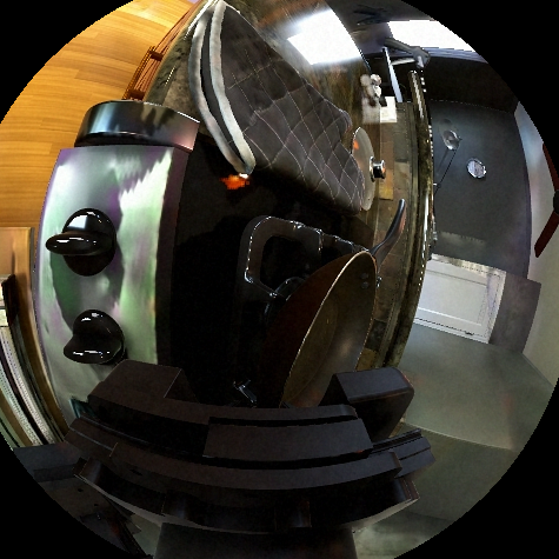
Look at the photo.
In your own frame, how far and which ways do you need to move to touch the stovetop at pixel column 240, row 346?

The gripper-frame move from the fingertips to the stovetop is 1.9 centimeters left, 2.3 centimeters up and 4.7 centimeters forward.

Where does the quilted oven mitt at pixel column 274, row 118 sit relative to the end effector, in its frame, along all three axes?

Seen from the gripper's frame, the fingertips reach the quilted oven mitt by moving 1.1 centimeters right, 22.6 centimeters up and 8.5 centimeters forward.

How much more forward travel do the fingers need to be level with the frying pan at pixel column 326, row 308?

The remaining forward travel before the fingers are even with the frying pan at pixel column 326, row 308 is 9.5 centimeters.

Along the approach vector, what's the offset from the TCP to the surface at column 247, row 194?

The forward offset of the surface at column 247, row 194 from the gripper's fingertips along the gripper's axis is 8.8 centimeters.

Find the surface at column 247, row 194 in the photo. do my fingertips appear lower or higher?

In the photo, the fingertips appear lower than the surface at column 247, row 194.

